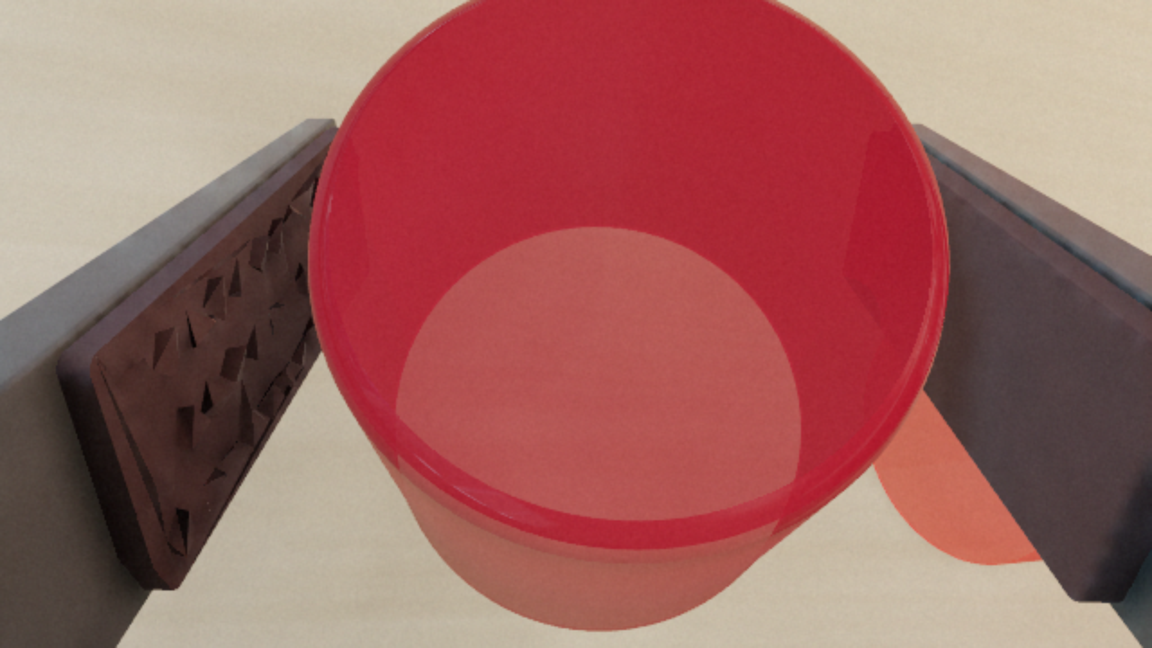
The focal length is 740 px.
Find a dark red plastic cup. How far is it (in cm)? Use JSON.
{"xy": [746, 206], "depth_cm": 6.3}
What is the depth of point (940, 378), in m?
0.071
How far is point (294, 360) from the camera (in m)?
0.072
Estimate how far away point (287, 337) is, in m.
0.071
